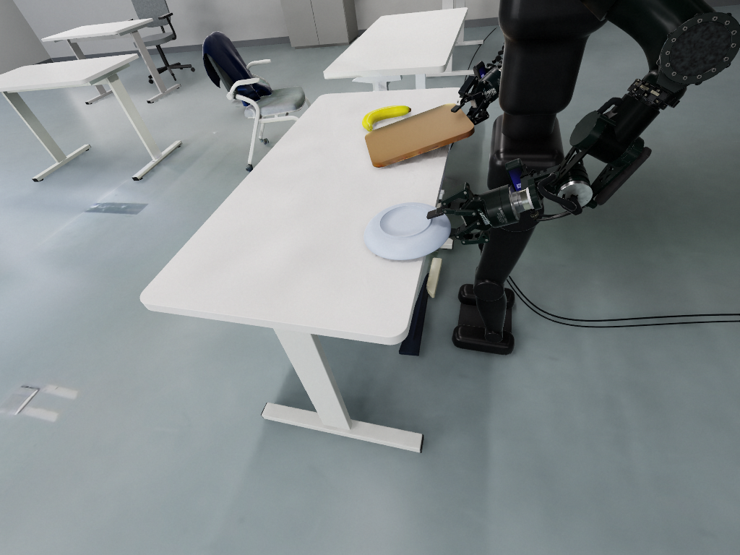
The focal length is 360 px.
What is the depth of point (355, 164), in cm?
109.2
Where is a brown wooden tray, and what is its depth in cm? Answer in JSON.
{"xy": [407, 133], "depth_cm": 110.7}
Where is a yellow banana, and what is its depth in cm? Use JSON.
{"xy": [366, 121], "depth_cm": 124.3}
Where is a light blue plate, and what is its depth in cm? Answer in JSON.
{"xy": [386, 232], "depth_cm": 79.2}
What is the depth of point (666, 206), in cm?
188.9
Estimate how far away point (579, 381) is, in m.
1.298
